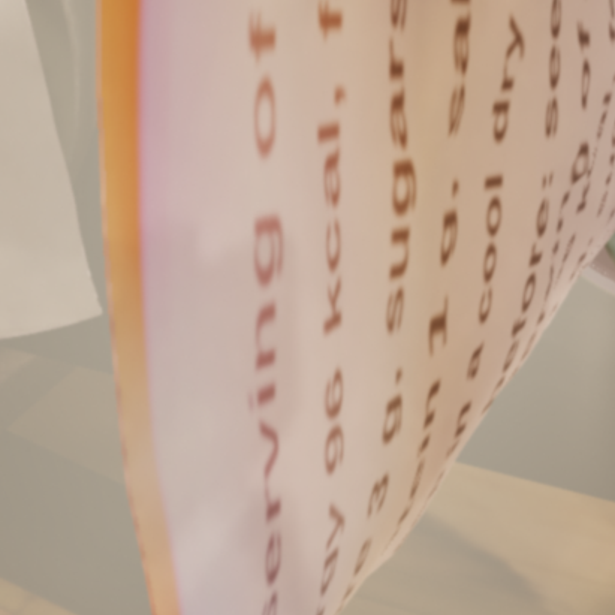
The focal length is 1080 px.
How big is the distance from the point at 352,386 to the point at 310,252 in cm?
2.0

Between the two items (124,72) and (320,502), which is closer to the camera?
(124,72)

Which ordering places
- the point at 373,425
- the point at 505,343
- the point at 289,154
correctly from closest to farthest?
1. the point at 289,154
2. the point at 373,425
3. the point at 505,343

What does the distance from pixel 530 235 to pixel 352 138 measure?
0.159ft

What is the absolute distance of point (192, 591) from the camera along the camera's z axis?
9.9 cm

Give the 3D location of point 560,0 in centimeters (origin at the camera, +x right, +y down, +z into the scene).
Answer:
(3.3, -4.1, 14.2)

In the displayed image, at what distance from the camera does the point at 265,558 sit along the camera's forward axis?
0.111 metres

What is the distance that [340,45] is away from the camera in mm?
104

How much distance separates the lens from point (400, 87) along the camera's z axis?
115 mm

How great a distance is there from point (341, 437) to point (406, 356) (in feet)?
0.049

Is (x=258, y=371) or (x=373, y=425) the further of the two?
(x=373, y=425)

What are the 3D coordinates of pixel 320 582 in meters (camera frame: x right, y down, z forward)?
(0.002, 0.032, 0.123)

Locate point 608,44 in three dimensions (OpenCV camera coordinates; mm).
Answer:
(45, -39, 158)

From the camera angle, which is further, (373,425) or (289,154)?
(373,425)

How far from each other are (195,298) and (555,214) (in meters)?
0.080

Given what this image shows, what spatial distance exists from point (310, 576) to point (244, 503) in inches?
0.78

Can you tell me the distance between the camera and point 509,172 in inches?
5.52

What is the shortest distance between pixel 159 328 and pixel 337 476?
39 millimetres

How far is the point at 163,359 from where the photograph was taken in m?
0.090

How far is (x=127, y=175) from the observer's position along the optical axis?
0.080 m

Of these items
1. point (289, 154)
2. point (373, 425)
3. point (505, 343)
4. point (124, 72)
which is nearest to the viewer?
point (124, 72)

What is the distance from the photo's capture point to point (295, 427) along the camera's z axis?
11.0 centimetres

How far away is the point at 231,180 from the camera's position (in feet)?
0.304
